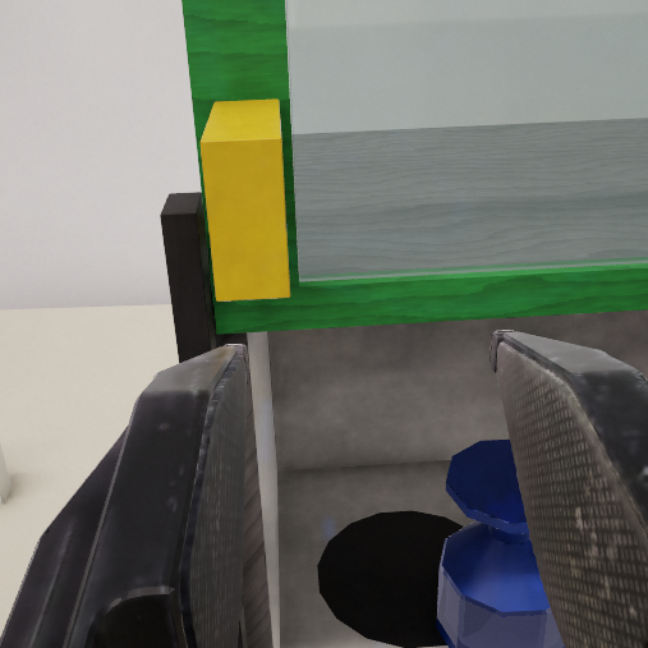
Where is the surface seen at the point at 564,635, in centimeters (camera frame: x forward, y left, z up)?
(8.1, -2.5, -3.3)

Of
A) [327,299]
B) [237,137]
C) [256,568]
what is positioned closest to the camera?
[237,137]

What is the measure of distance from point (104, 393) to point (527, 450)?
0.52 m

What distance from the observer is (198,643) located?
0.199 ft

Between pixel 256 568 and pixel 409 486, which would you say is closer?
pixel 256 568

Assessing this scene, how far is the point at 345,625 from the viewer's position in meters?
0.27

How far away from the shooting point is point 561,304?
0.16 m

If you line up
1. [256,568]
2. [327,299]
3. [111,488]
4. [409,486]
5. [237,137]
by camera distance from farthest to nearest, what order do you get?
1. [409,486]
2. [256,568]
3. [327,299]
4. [237,137]
5. [111,488]

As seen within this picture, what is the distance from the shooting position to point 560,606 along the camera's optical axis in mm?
82

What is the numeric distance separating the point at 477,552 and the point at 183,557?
209 millimetres

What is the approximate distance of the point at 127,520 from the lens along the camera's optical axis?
0.06 m

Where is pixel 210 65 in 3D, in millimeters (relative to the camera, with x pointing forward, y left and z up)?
(137, 21, 47)

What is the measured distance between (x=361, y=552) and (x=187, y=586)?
0.848 ft

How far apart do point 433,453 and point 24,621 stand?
1.000 feet

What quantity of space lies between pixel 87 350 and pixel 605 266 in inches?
21.37

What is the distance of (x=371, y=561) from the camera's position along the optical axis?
30.0 centimetres

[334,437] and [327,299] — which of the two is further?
[334,437]

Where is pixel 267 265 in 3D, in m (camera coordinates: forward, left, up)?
(0.121, 0.009, 0.009)

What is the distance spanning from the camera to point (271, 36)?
0.14 metres

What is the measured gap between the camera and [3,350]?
644mm

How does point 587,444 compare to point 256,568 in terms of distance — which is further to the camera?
point 256,568

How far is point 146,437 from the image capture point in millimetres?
71

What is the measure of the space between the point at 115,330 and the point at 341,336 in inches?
15.59
